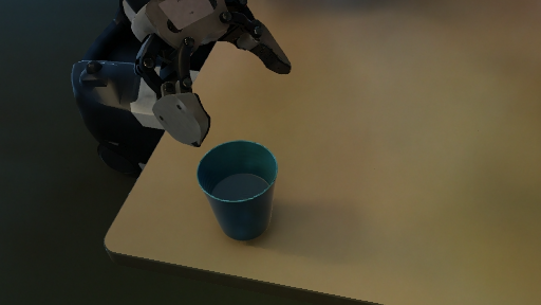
depth at pixel [104, 35]:
1598 millimeters.
the blue plastic cup at [250, 181] camera distance:
545 millimeters.
pixel [187, 229] range from camera:
561 millimeters.
closer to camera (pixel [179, 184] vs pixel [117, 77]):
Pixel [179, 184].
